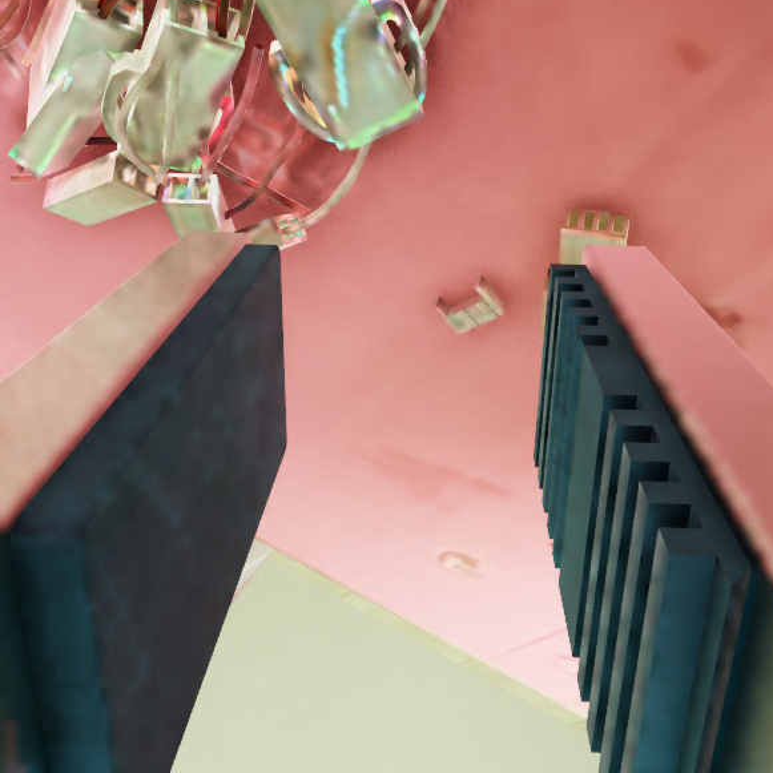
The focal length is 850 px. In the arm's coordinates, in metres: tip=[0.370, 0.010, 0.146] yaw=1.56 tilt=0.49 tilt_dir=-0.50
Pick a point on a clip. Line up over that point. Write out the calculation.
Clip: at (463, 311)
Where the gripper would land: (524, 75)
Gap right in the picture: about -0.006 m
Gap up in the picture: about -0.044 m
Picture right, in the arm's axes = (cos(yaw), sin(yaw)) = (cos(1.56), sin(1.56)) = (0.011, 1.000)
Picture up, in the arm's axes = (-sin(yaw), cos(yaw)) = (-1.000, 0.011)
Move = gap right * picture right + gap up * picture up = -0.006 * (0.011, 1.000) + (-0.044) * (-1.000, 0.011) = (0.044, -0.006) m
Target = tip + move = (0.370, 0.010) + (0.044, -0.006) = (0.414, 0.004) m
Distance to move = sqrt(0.044^2 + (-0.006)^2) = 0.044 m
Lined up to begin with (within 0.02 m)? 0.044 >= 0.02, so no
